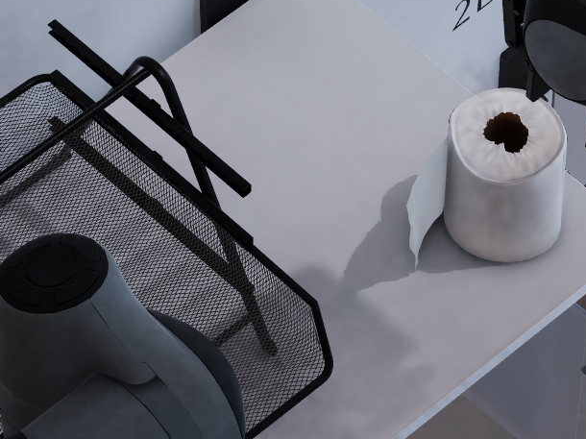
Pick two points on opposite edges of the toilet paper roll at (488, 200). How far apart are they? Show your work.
Physical size ≈ 13.7 cm
Opposite edges: (479, 93), (494, 261)
Apparent size = √((494 - 479)² + (261 - 93)²) = 169 px
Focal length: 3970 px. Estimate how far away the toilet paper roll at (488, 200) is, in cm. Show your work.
Distance from the camera = focal length · physical size / apparent size = 3970 · 13.7 / 169 = 321.8 cm
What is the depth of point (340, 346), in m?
3.140
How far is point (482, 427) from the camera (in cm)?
400.2
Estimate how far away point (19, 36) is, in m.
3.143
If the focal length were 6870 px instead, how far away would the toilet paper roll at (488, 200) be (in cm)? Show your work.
Distance from the camera = focal length · physical size / apparent size = 6870 · 13.7 / 169 = 556.9 cm
